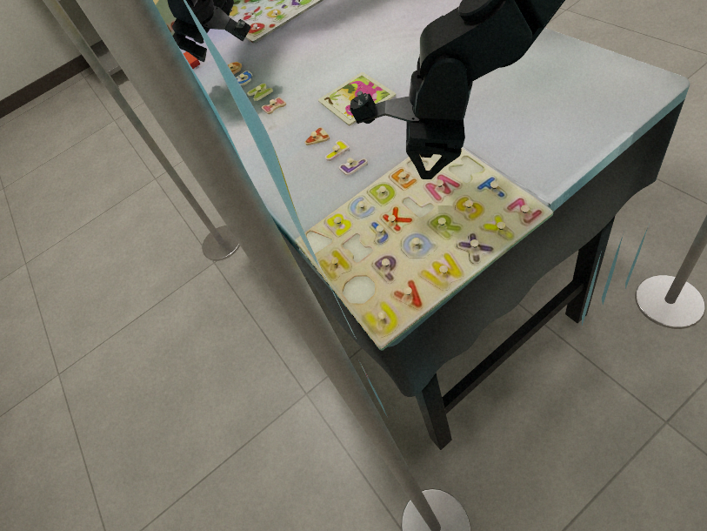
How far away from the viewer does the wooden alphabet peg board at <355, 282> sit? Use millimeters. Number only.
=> 659
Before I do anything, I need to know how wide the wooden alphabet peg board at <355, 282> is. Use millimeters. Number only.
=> 289
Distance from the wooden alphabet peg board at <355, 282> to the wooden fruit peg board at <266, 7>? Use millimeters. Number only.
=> 833
